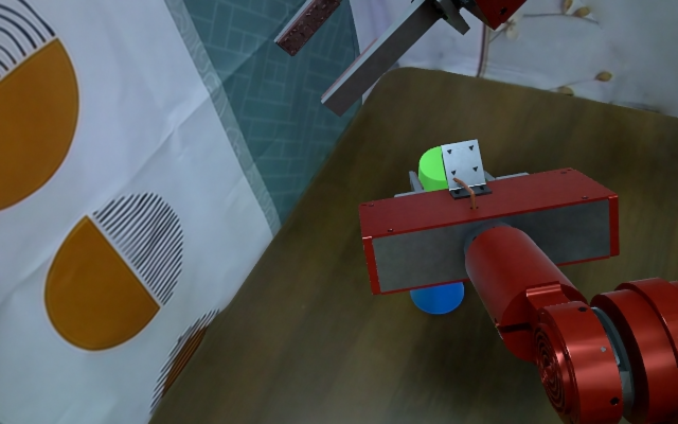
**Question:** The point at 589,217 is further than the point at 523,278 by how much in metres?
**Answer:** about 0.085 metres

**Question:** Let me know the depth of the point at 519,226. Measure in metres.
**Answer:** about 0.356 metres

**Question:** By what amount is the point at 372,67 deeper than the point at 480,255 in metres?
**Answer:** about 0.051 metres

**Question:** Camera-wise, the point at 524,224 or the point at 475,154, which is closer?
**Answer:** the point at 524,224

